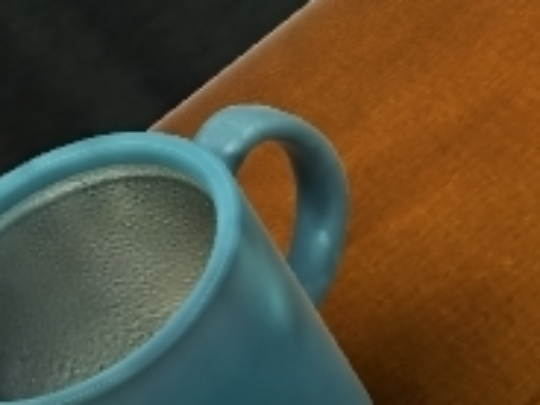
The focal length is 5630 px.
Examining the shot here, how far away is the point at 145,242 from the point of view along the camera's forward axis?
1238mm

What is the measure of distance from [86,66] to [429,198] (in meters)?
0.876

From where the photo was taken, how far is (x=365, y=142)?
1.327 metres

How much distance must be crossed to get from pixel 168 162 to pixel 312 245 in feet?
0.159

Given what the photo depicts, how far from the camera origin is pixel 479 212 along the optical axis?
1.284 m

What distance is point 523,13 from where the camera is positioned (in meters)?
1.333

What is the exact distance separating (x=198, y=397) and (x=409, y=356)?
0.098 meters

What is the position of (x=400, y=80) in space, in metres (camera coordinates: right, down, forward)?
(0.031, -0.029, 1.339)

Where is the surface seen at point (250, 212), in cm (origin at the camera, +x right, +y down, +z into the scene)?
(-0.4, 0.2, 119.4)

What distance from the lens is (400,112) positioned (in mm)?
1328

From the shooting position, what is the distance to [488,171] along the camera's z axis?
1293 mm

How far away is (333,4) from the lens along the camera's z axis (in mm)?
1389

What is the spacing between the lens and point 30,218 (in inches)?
48.45

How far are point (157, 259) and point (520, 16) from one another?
136 millimetres

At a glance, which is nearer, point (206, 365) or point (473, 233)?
point (206, 365)

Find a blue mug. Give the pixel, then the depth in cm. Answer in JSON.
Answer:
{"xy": [130, 371], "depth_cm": 116.4}
